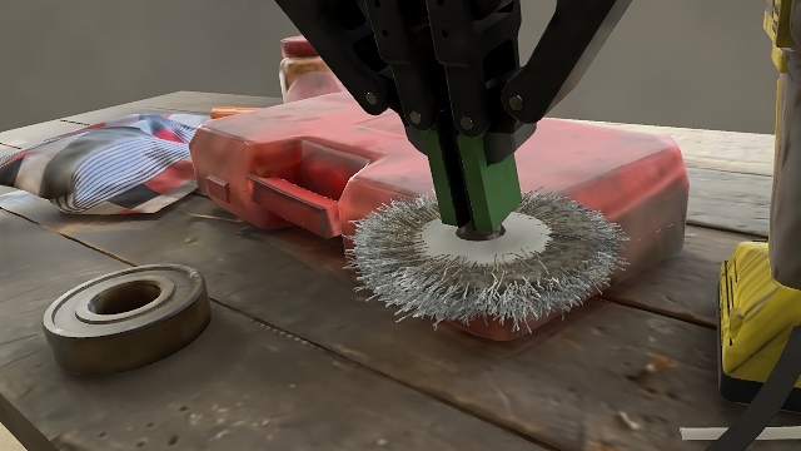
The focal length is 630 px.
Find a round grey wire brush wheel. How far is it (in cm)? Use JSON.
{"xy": [474, 263], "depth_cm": 20.9}
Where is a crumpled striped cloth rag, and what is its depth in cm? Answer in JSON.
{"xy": [99, 168], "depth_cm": 77.0}
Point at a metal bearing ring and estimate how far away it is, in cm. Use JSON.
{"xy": [144, 297], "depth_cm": 48.6}
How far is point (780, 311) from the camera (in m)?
0.31
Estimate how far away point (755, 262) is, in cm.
34.8
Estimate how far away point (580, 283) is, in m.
0.20
